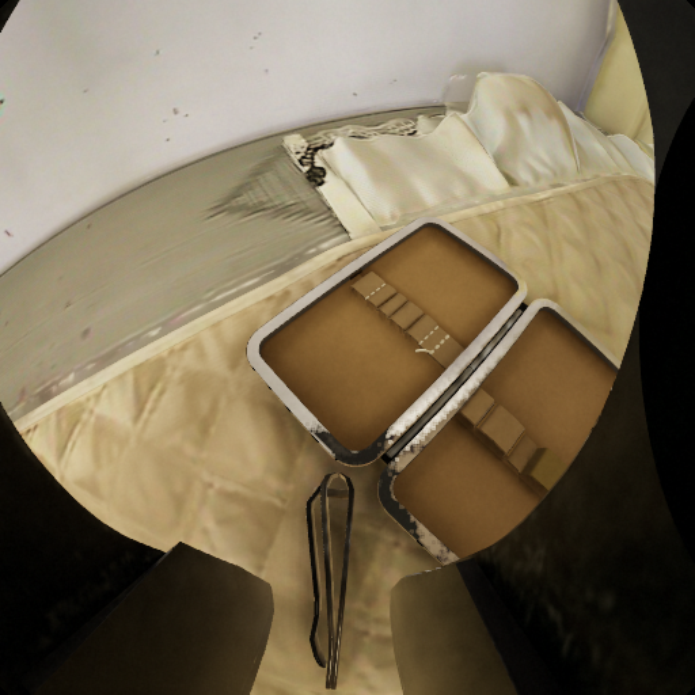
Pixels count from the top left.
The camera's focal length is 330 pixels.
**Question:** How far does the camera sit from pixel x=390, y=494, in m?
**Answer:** 0.088 metres

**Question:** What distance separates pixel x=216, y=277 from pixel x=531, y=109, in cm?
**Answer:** 26.9 centimetres

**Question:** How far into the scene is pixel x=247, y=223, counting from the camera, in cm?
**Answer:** 17.4 centimetres

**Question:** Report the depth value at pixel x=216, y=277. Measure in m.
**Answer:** 0.155 metres

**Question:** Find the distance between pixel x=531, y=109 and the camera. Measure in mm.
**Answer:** 194 millimetres

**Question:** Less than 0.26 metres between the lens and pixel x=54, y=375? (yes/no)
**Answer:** yes

